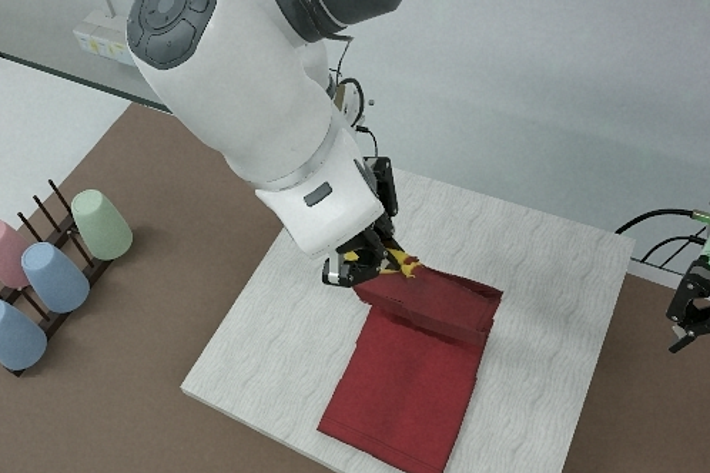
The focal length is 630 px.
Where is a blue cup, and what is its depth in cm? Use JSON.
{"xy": [36, 261], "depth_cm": 95.4}
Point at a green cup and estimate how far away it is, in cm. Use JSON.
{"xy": [100, 218], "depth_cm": 100.4}
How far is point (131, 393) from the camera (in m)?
0.950
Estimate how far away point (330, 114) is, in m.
0.439
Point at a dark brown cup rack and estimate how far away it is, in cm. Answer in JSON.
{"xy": [67, 225], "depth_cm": 113.2}
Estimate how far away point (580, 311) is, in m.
0.798
